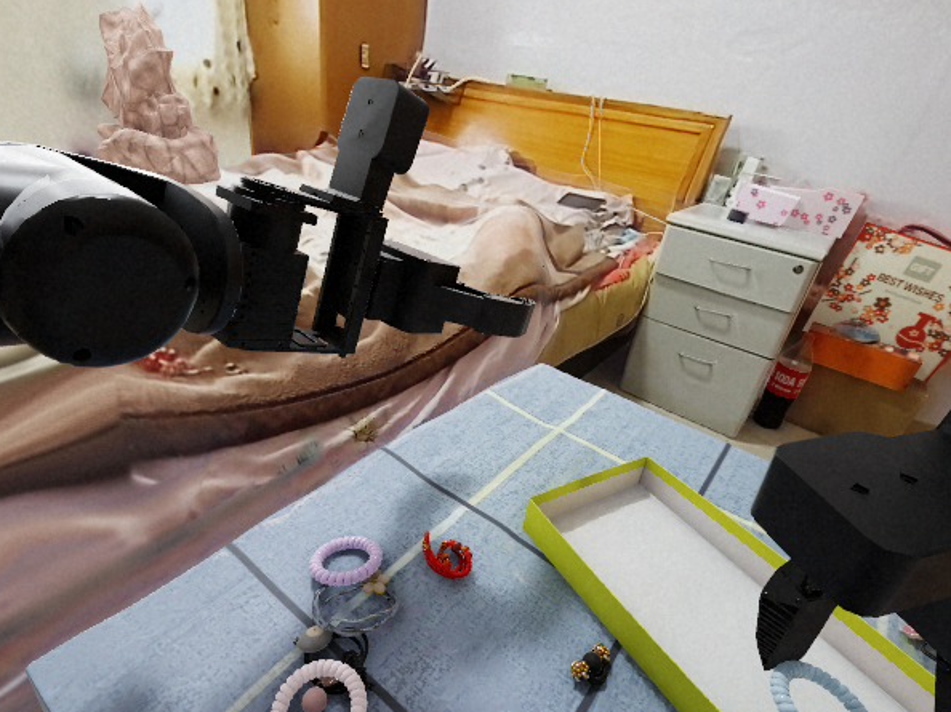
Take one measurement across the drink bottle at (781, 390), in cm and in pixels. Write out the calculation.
True size ~ 32.9 cm
Edges: (763, 427), (810, 333)
Size in the image = sqrt((810 - 763)**2 + (427 - 333)**2) = 105 px
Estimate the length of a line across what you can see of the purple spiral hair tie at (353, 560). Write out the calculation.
True size ~ 5.2 cm
Edges: (310, 560), (381, 560)
Size in the image = 381 - 310 = 71 px
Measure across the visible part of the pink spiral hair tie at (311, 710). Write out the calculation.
True size ~ 5.3 cm
Edges: (272, 710), (366, 710)
Size in the image = 366 - 272 = 94 px
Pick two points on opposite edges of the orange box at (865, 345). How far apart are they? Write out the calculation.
True size ~ 15.4 cm
Edges: (855, 376), (872, 326)
Size in the image = sqrt((872 - 855)**2 + (376 - 326)**2) = 53 px
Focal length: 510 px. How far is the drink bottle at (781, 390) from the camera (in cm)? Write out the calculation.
Depth = focal length * true size / size in the image = 510 * 32.9 / 105 = 159.8 cm
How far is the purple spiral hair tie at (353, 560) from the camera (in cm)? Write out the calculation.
Depth = focal length * true size / size in the image = 510 * 5.2 / 71 = 37.4 cm
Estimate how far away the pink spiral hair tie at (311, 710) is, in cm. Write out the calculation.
Depth = focal length * true size / size in the image = 510 * 5.3 / 94 = 28.8 cm
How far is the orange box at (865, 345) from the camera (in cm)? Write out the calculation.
Depth = focal length * true size / size in the image = 510 * 15.4 / 53 = 148.2 cm
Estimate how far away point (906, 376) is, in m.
1.475
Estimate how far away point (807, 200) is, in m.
1.509
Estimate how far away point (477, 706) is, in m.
0.322
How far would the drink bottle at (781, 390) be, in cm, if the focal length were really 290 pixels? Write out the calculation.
Depth = focal length * true size / size in the image = 290 * 32.9 / 105 = 90.9 cm
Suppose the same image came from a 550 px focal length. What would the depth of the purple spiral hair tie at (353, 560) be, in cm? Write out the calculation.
Depth = focal length * true size / size in the image = 550 * 5.2 / 71 = 40.3 cm
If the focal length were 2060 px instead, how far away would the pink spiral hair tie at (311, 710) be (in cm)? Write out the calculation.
Depth = focal length * true size / size in the image = 2060 * 5.3 / 94 = 116.1 cm
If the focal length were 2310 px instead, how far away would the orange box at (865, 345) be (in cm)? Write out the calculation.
Depth = focal length * true size / size in the image = 2310 * 15.4 / 53 = 671.2 cm
